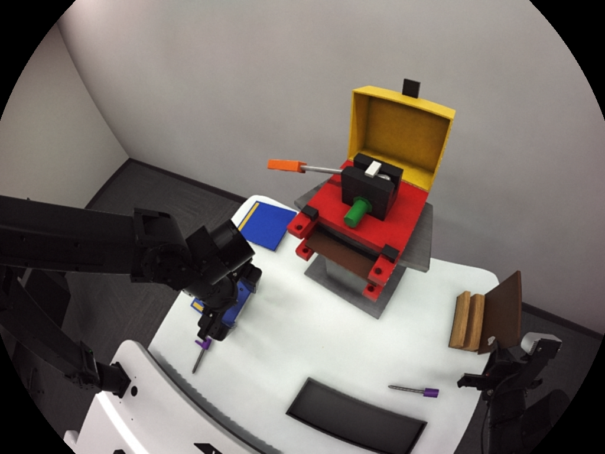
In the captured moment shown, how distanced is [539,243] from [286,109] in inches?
44.33

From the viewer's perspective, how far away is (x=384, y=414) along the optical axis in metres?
0.273

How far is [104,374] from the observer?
0.752 feet

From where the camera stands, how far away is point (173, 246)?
198 mm

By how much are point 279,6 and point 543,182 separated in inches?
36.89

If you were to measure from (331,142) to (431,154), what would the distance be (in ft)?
1.726

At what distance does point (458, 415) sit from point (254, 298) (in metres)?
0.499

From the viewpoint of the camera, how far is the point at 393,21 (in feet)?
1.087

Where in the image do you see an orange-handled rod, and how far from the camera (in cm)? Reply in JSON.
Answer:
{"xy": [285, 165], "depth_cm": 32.8}

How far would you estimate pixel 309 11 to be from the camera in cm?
39.3

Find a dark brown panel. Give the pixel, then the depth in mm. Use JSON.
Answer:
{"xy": [495, 307], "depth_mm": 272}

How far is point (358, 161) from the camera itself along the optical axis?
24.6cm

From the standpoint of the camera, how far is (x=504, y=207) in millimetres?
529

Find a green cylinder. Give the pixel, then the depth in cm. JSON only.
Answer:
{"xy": [360, 208], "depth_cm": 24.5}

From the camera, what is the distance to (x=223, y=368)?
0.365 meters

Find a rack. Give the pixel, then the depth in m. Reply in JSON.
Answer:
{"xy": [464, 324], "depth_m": 0.306}

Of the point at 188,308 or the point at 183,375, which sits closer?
the point at 183,375

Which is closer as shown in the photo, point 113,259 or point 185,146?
point 113,259

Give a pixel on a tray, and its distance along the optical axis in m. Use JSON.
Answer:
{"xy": [307, 406], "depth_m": 0.305}

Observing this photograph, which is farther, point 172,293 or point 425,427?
point 172,293

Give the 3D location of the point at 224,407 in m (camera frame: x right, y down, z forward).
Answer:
(-0.155, 0.356, 0.316)

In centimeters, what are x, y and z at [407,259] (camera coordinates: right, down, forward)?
(13.2, 4.0, 25.4)

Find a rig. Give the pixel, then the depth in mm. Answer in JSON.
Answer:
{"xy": [414, 124], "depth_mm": 270}
